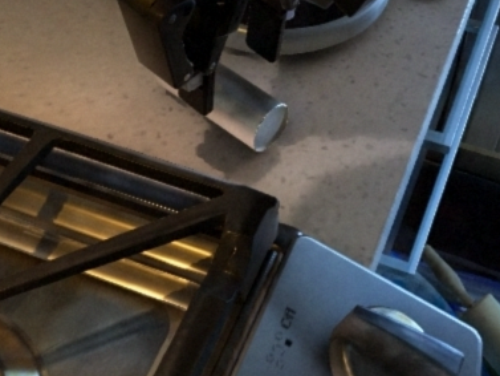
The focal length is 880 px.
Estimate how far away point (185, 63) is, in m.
0.417
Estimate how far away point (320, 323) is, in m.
0.415
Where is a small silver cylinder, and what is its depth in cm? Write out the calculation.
Location: (239, 110)
Endpoints: (228, 131), (257, 86)
Size in the image = sqrt((257 - 228)^2 + (131 - 86)^2) = 54 px
Physical size ≈ 3.0 cm
Depth = focal length * physical size / size in the image = 880 * 3.0 / 54 = 48.9 cm
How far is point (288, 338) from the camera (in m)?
0.406
